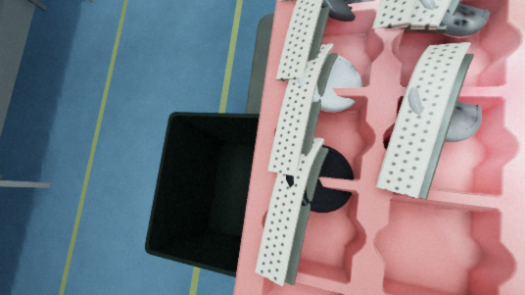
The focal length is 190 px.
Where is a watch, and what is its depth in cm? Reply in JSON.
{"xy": [300, 134], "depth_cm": 13.5}
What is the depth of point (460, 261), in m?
0.130
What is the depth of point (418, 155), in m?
0.117
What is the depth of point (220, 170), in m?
1.181
